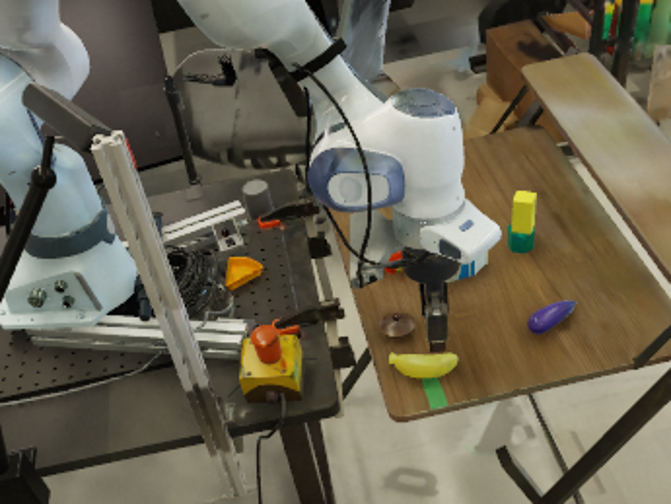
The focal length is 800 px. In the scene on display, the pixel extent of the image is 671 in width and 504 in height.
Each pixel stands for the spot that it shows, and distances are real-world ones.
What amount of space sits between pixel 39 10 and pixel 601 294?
2.801 ft

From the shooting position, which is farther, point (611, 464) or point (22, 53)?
point (611, 464)

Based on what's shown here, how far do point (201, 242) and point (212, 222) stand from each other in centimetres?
4.2

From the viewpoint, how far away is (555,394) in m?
1.935

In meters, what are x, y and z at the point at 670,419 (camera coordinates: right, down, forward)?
(0.777, 0.389, 1.834)

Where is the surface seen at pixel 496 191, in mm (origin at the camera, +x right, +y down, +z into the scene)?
(288, -106, 1443)

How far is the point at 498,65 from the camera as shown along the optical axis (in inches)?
111.43

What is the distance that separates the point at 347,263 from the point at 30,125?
0.544m

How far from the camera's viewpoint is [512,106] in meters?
1.561

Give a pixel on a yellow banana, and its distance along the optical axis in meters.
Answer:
[438,364], 1.111 meters

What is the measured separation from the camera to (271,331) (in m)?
1.067

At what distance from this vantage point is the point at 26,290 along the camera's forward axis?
1.184 metres

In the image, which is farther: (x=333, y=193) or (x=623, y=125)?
(x=623, y=125)

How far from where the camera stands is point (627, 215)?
3.733 ft

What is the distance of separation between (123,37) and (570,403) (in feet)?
4.796

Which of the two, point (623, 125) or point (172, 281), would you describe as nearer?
point (172, 281)

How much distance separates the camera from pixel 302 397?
3.621 feet

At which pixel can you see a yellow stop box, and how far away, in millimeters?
(261,374), 1074 millimeters

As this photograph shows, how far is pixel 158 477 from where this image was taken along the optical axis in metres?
1.897
